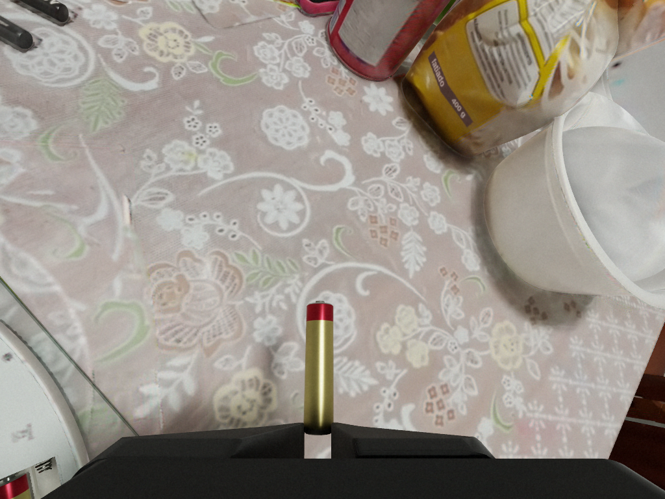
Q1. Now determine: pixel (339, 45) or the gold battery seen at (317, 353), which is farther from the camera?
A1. pixel (339, 45)

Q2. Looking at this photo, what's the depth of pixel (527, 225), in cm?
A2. 25.7 centimeters

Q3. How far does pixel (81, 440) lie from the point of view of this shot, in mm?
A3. 149 millimeters

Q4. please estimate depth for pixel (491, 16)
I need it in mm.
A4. 211 millimeters

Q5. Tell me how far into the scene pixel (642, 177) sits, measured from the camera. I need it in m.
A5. 0.231 meters

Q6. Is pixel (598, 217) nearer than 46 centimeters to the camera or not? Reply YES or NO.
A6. YES

